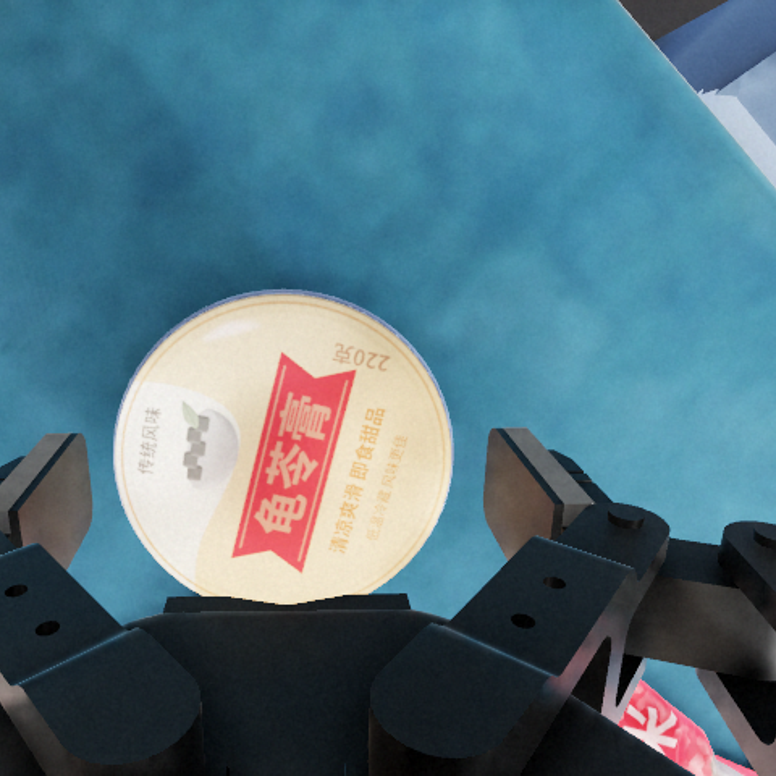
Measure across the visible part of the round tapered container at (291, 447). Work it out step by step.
Actual span ≈ 7.6 cm
Edge pixels: (113, 447), (452, 447)
Span in pixels = 452 − 113 = 339 px
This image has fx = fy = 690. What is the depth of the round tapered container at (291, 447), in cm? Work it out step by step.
Depth = focal length × actual span ÷ span in pixels = 690 × 7.6 ÷ 339 = 15.5 cm
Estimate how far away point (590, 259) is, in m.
0.20
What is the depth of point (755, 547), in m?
0.10
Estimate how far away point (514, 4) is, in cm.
18.1
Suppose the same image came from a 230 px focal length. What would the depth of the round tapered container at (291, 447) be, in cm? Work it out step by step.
Depth = focal length × actual span ÷ span in pixels = 230 × 7.6 ÷ 339 = 5.2 cm
